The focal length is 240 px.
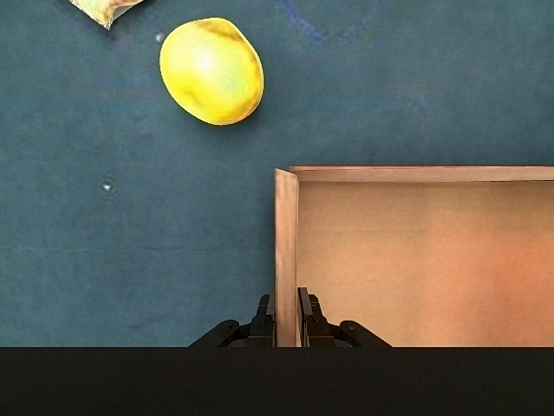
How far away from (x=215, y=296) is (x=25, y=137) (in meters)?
0.238

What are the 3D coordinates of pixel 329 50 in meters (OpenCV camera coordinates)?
(0.049, -0.147, 0.220)

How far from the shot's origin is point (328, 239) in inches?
9.26

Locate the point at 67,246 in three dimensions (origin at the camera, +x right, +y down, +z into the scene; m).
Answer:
(-0.210, 0.038, 0.254)

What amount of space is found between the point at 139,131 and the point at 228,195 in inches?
4.09

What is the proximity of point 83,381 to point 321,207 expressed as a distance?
216mm

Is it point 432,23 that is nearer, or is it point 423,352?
point 423,352

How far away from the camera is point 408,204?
0.228 m

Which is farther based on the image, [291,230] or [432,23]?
[432,23]

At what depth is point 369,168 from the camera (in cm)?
12.9

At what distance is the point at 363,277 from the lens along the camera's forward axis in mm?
240

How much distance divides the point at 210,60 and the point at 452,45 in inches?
8.74

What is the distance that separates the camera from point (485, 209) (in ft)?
0.745

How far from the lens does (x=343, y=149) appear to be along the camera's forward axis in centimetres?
23.3

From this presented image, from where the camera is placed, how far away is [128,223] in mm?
249

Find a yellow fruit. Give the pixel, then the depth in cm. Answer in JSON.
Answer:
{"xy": [213, 61], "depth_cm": 15.5}

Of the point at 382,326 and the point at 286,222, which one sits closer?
the point at 286,222

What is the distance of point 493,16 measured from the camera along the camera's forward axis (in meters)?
0.212
